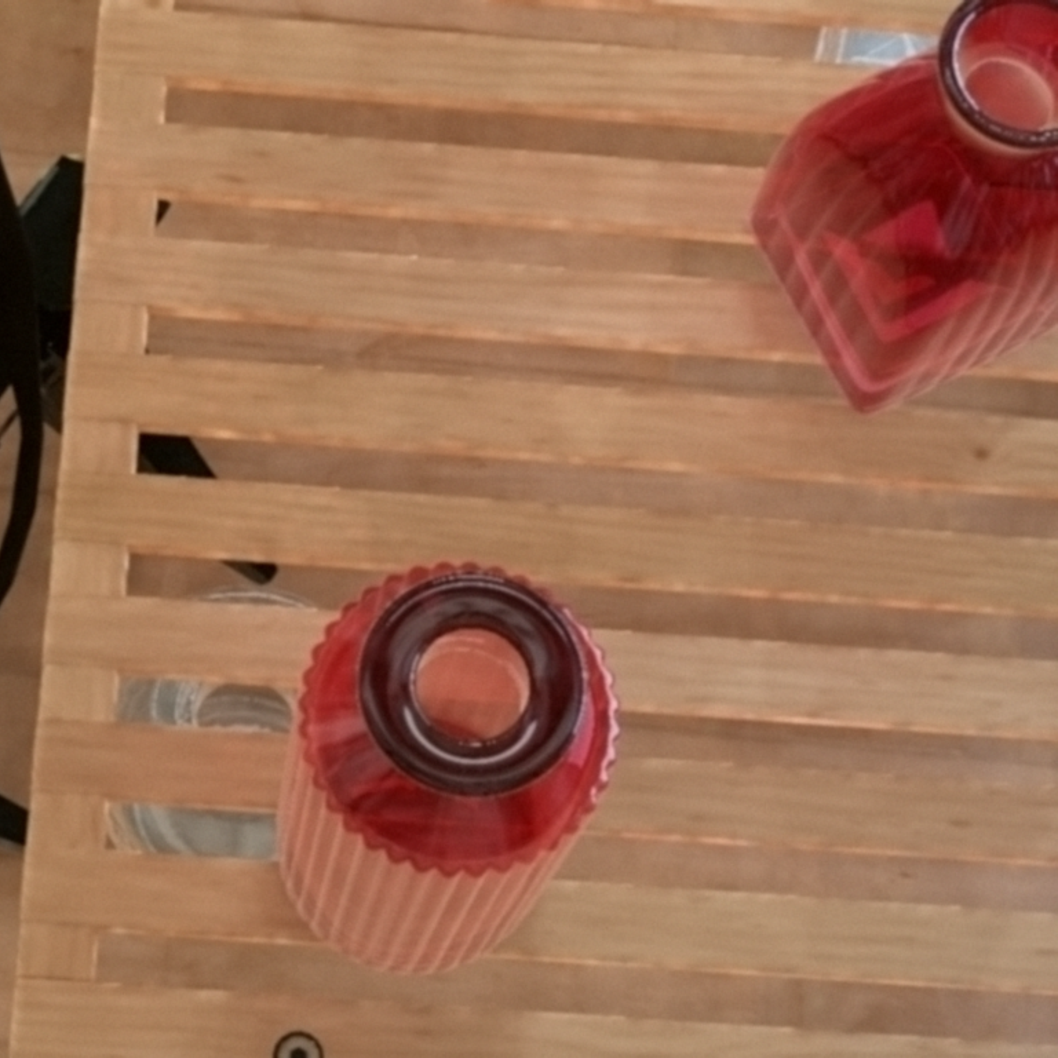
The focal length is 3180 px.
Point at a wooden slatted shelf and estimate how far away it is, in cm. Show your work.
Pixel: (109, 328)
Endpoints: (52, 529), (913, 529)
Size in pixels = 913 - 52 = 861 px
Physical size ~ 17.7 cm
Distance from the camera = focal length * physical size / size in pixels = 3180 * 17.7 / 861 = 65.4 cm
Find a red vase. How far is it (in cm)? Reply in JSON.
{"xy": [475, 674], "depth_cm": 58.6}
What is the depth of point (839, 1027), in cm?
79.3
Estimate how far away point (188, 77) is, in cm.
67.4
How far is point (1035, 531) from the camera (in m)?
0.834
